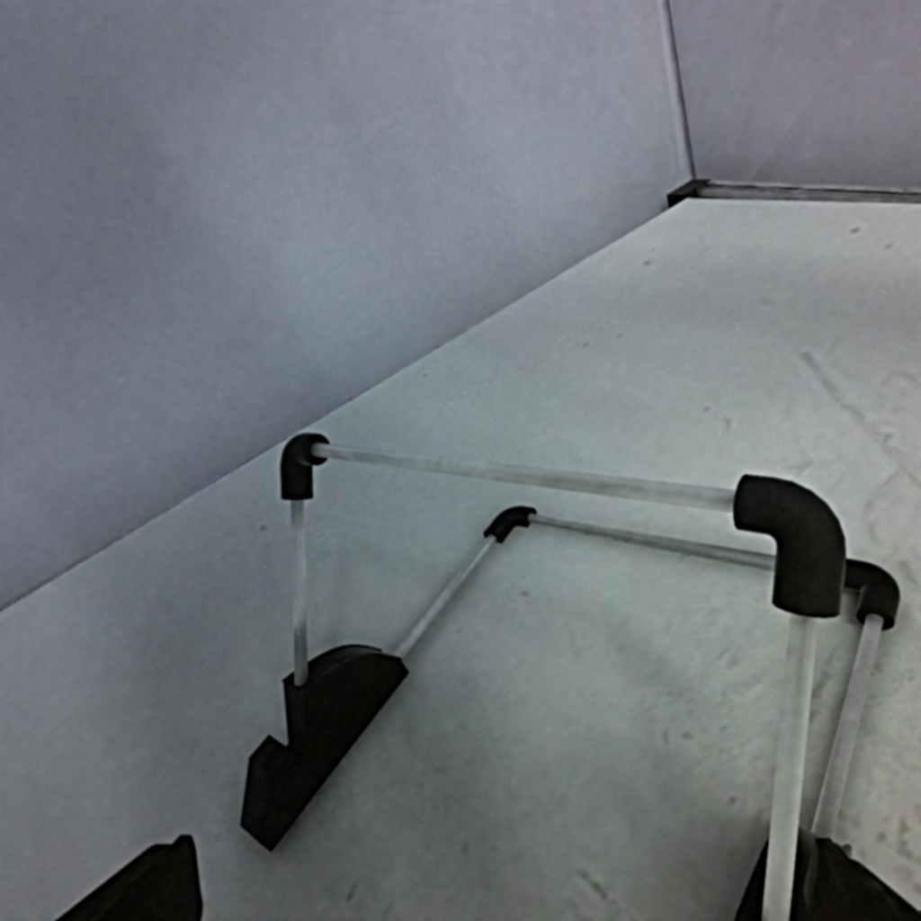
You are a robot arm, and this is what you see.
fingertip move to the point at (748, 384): Right: 132 mm, then up: 22 mm, then forward: 261 mm.
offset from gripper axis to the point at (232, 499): Left: 180 mm, then down: 74 mm.
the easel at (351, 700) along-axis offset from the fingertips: 124 mm.
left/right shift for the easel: Left: 51 mm.
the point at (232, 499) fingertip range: 378 mm.
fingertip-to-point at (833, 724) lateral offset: Right: 102 mm.
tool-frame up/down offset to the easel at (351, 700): Down: 72 mm.
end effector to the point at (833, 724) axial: 91 mm.
